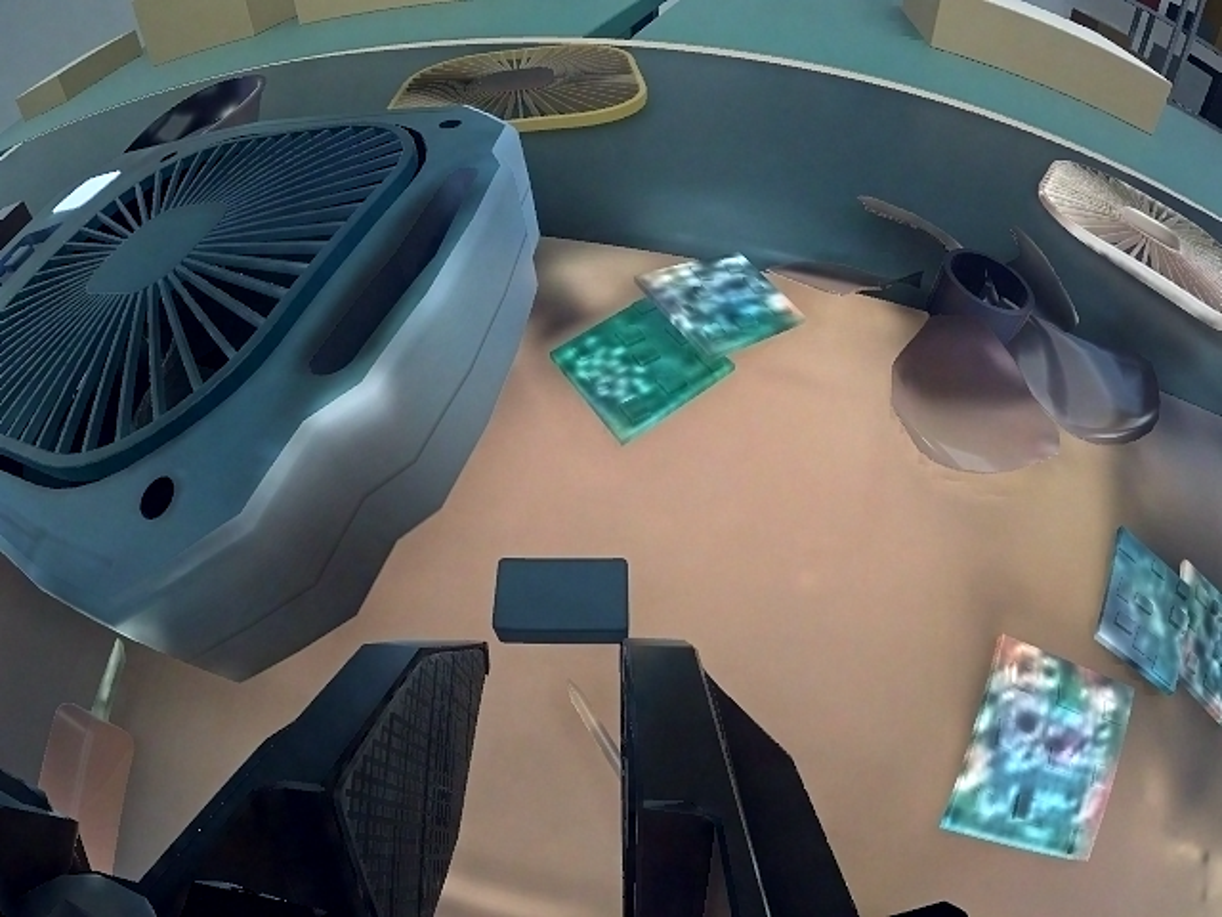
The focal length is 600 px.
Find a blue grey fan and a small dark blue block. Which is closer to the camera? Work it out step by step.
Blue grey fan: at (340, 363), depth ≈ 11.5 cm
Small dark blue block: at (535, 612), depth ≈ 8.4 cm
Depths: 8.4 < 11.5
Answer: small dark blue block
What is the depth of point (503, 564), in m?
0.089
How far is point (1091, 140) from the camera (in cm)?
34.9
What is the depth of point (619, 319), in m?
0.178
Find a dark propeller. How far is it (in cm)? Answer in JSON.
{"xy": [1012, 327], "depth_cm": 16.2}
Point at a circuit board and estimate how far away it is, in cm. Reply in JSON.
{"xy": [711, 316], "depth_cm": 17.4}
